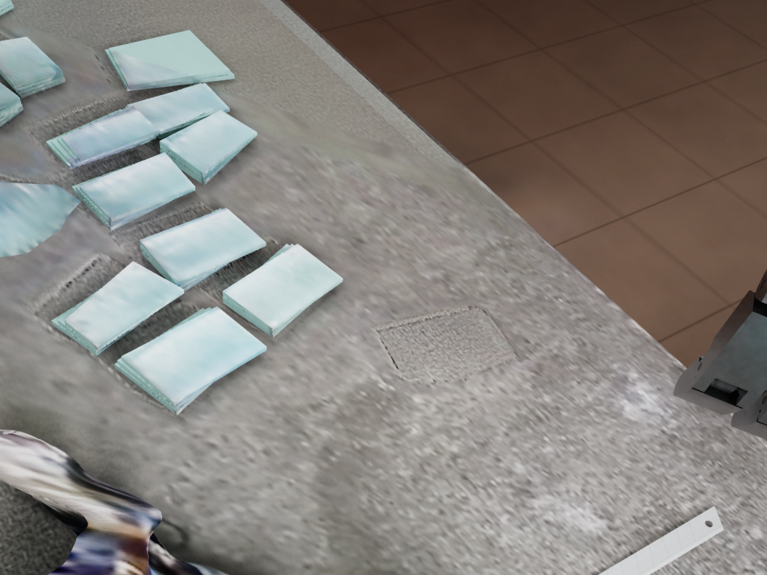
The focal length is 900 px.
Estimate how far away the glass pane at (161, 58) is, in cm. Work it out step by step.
Actual size: about 8.4 cm
Endpoints: (116, 66), (211, 51)
Apparent size = sqrt((211 - 116)^2 + (66 - 51)^2) = 96 px
Distance = focal length * actual size / apparent size = 900 * 8.4 / 96 = 78.8 cm
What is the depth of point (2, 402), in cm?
54.4
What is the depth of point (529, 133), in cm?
215.2
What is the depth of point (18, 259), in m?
0.621
